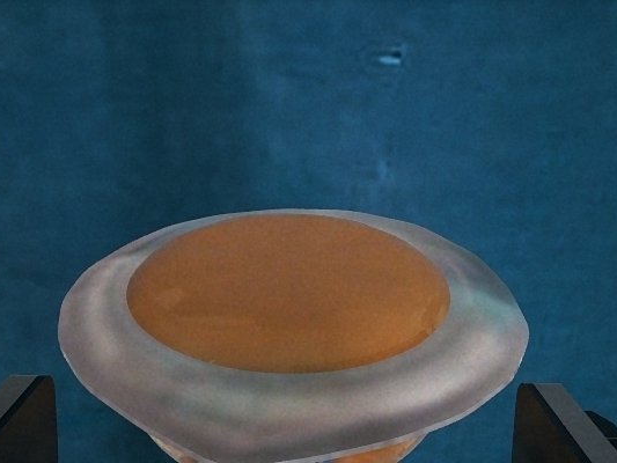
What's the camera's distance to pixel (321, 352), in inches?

5.1 inches

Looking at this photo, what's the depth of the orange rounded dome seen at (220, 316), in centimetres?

13.6 centimetres

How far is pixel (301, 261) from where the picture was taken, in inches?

6.1 inches

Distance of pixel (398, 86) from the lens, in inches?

13.6 inches

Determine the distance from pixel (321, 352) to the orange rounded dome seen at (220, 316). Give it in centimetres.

1.9 centimetres

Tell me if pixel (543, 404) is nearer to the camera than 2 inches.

Nope

